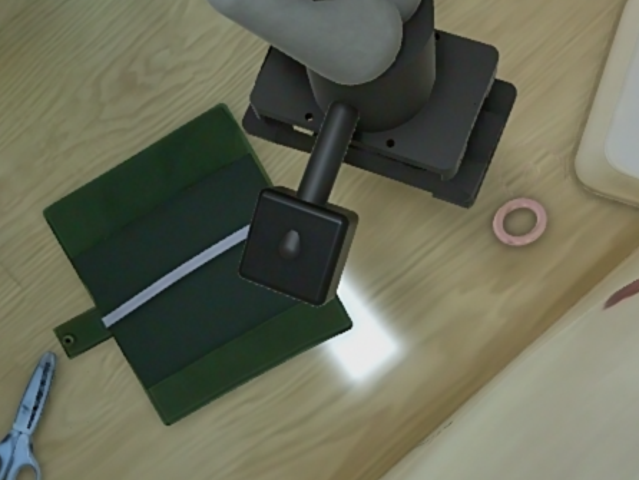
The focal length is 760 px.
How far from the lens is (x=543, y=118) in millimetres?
665

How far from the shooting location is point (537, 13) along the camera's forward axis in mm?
674

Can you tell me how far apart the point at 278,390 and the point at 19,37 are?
0.400 metres

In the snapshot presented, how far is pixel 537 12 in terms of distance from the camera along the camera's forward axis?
67.4 cm

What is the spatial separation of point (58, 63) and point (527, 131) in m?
0.428

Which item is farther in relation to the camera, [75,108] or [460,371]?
[75,108]

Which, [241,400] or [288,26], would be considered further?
[241,400]

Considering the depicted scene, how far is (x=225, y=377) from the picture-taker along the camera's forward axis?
66.5cm

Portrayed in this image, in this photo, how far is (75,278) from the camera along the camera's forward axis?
27.15 inches

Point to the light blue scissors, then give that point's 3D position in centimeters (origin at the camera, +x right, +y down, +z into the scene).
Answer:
(10, 454), at (-27.4, 19.1, 67.2)

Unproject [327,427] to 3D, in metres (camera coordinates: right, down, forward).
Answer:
(0.007, 0.164, 0.658)

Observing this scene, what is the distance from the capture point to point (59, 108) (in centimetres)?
70.5

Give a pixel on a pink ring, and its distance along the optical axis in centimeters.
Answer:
[543, 219], 64.9 centimeters

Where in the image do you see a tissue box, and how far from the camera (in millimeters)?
[609, 156], 576 millimeters

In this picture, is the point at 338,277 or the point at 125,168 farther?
the point at 125,168

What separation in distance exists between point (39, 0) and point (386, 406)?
48.4 cm

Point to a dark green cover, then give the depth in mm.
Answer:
(202, 184), 684 mm

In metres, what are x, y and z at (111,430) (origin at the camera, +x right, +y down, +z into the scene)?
(-0.186, 0.170, 0.674)

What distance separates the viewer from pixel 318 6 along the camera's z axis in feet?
0.880

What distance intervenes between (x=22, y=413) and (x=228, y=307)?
0.677ft

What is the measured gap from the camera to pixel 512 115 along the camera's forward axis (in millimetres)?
668
